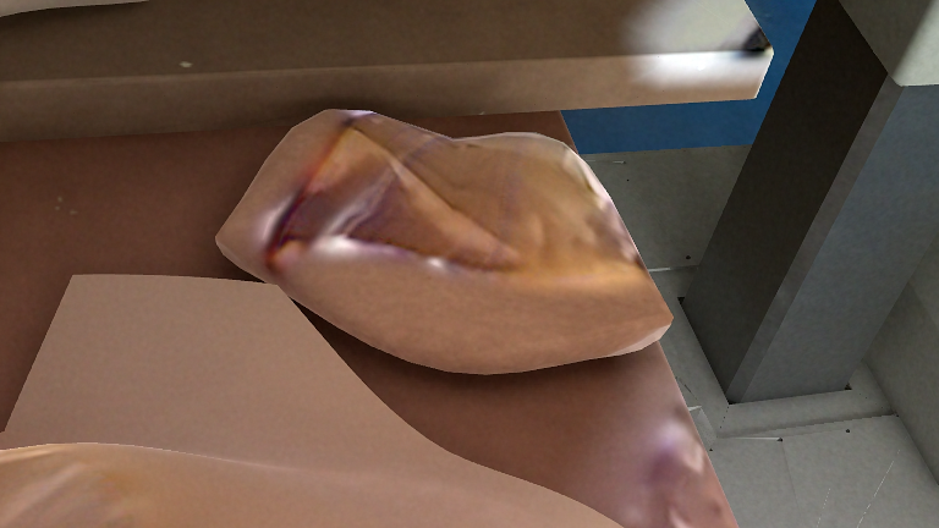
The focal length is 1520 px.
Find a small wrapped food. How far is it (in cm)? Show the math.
Pixel: (405, 202)
Edge pixels: (228, 218), (649, 271)
Apparent size = √((649 - 228)² + (271 - 218)²) = 424 px
Actual size ≈ 16.9 cm
Distance from the camera = focal length × actual size / apparent size = 1520 × 16.9 / 424 = 60.6 cm
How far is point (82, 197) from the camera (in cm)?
62.5
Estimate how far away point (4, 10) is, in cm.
61.6
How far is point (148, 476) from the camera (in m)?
0.431
